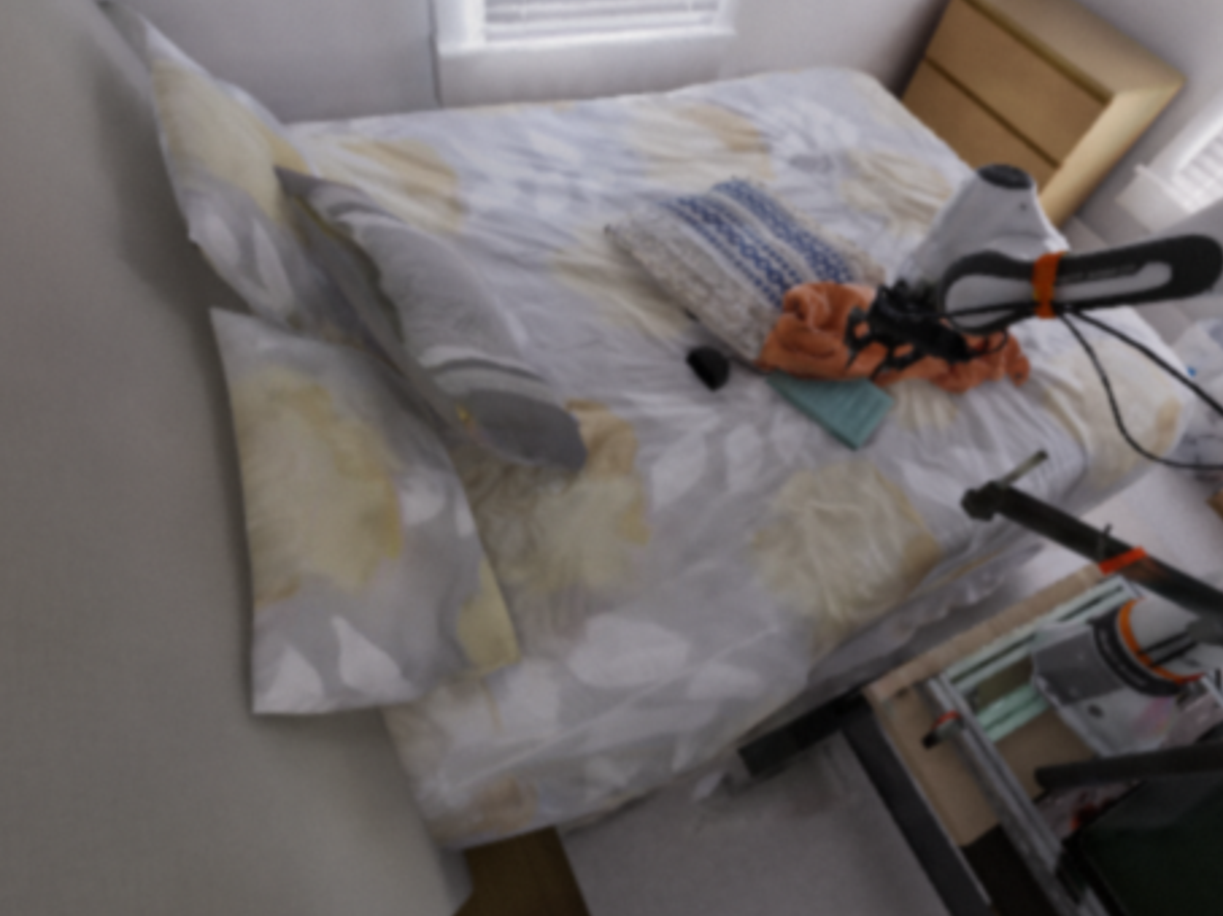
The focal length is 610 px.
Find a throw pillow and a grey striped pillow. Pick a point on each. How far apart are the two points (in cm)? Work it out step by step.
Throw pillow: at (749, 260), depth ≈ 131.9 cm
Grey striped pillow: at (441, 358), depth ≈ 90.7 cm
Difference across the image ≈ 62.9 cm
Depth difference = 131.9 - 90.7 = 41.2 cm
Distance = √(difference across the image² + depth difference²) = √(62.9² + 41.2²) = 75.2 cm
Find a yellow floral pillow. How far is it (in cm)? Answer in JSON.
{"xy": [263, 231], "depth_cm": 89.4}
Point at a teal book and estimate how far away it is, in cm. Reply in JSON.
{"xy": [854, 425], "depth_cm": 126.0}
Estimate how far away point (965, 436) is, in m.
1.31
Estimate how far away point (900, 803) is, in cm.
149.9
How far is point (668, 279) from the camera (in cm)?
132.5
